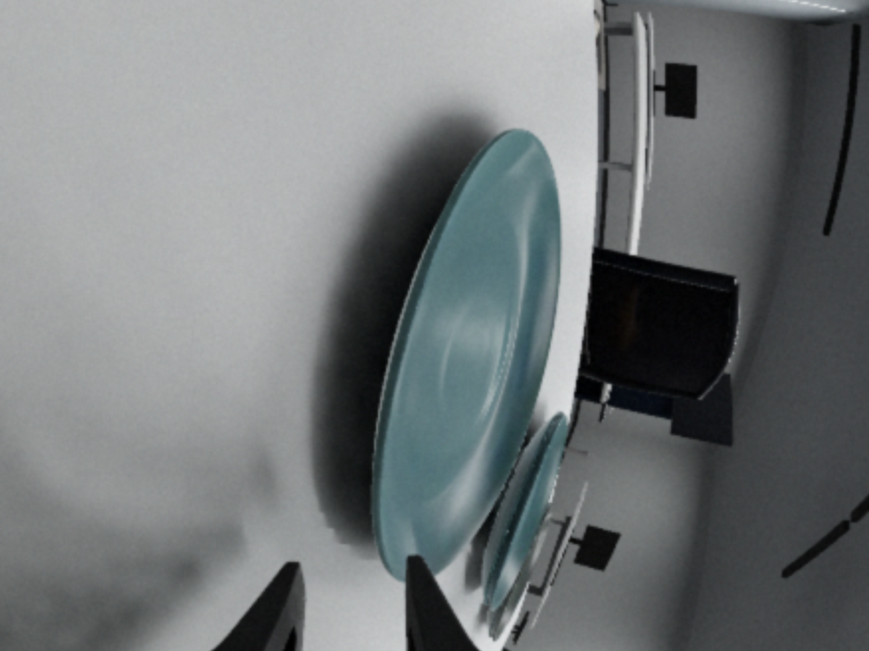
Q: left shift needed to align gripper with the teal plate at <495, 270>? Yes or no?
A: No.
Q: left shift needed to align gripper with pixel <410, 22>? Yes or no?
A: No.
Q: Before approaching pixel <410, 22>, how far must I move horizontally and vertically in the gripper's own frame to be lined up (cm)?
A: 1.5 right, then 12.8 up
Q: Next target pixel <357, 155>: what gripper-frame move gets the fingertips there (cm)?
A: 0.0 right, then 8.8 up, then 4.6 forward
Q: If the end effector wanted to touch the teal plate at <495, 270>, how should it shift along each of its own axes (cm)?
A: 5.6 right, then 4.0 up, then 12.1 forward
